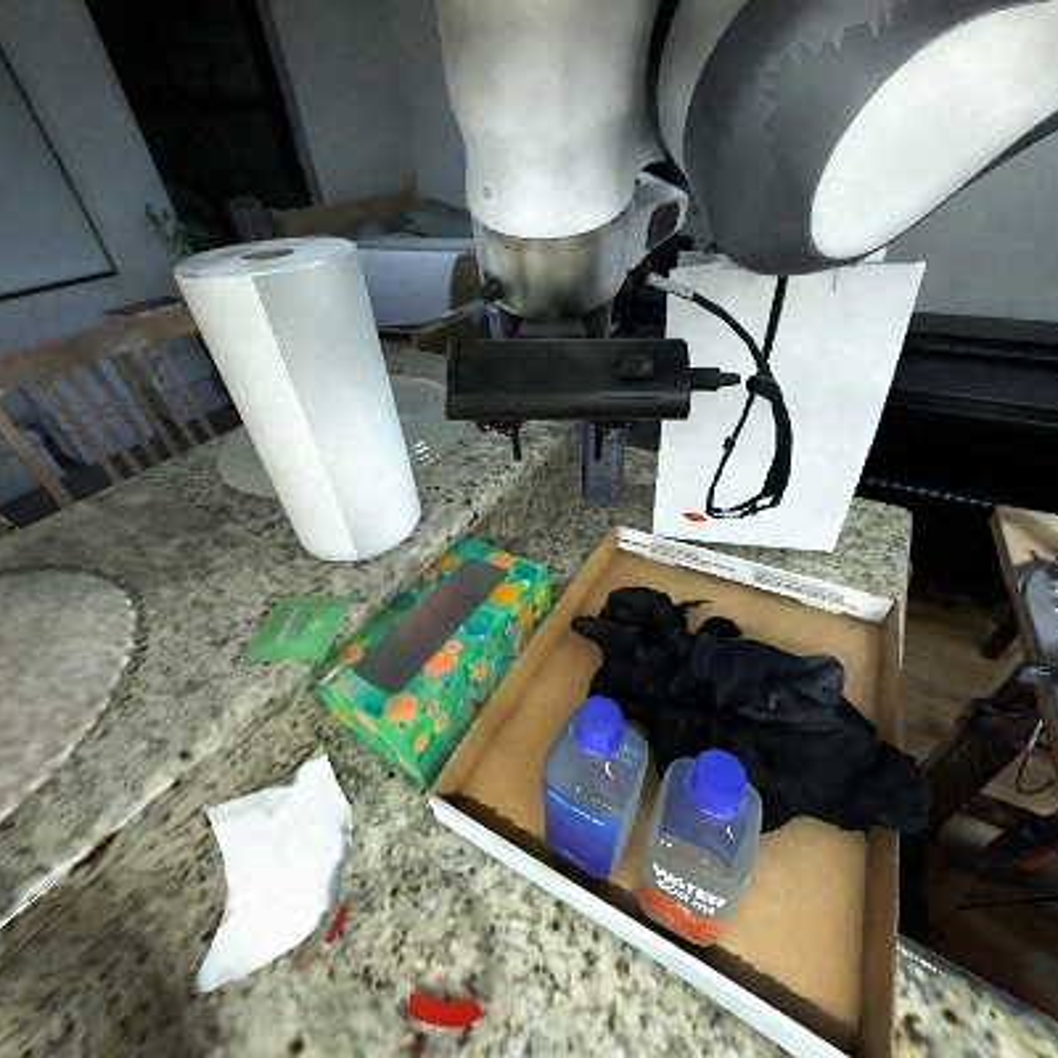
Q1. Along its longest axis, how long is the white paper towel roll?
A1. 11.8 inches

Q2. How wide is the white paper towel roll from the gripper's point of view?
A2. 5.2 inches

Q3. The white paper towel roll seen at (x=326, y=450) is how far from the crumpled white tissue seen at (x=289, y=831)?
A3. 12.9 inches

